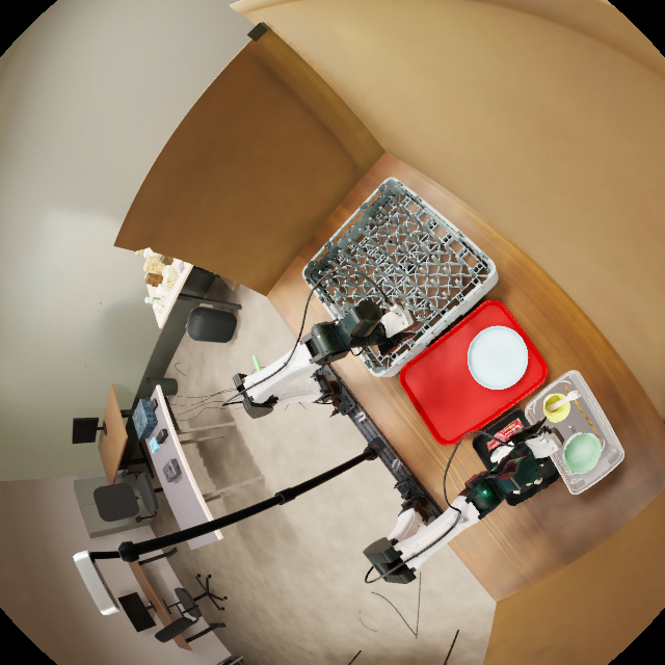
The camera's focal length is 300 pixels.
spatial distance the green bowl at [583, 453] to the red tray at [468, 405] (centimetres):
40.7
the green bowl at [583, 453] distance from viewpoint (centimetres):
58.9
deeper object, the light blue plate at [496, 346] vs the gray dishwasher rack at [394, 185]:
gray dishwasher rack
sensor-to-red tray at [468, 405] distance (centimetres):
82.1
the surface at [444, 553] depth (centimetres):
143.4
the surface at [270, 356] / the gray dishwasher rack at [394, 185] distance (centimetres):
170.7
the surface at [204, 121] depth from viewpoint (centimetres):
61.2
